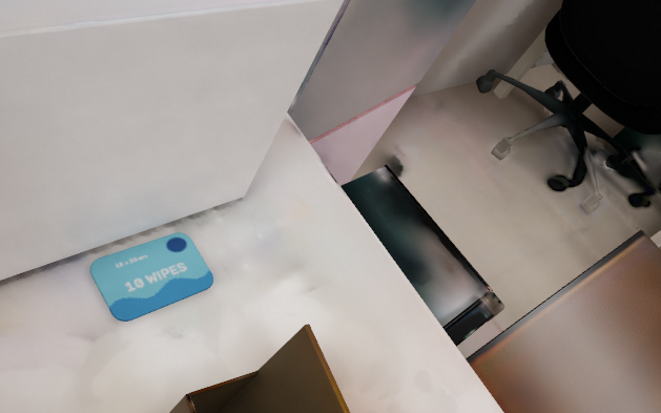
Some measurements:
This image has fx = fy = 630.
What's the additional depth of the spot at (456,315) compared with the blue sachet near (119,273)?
Close to 51.5 centimeters.

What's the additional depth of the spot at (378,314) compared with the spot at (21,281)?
Close to 12.3 centimeters.

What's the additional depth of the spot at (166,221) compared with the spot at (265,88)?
Close to 8.2 centimeters.

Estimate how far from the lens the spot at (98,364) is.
Depth: 48.0 centimeters.

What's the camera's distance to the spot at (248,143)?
I'd say 53.3 centimeters.

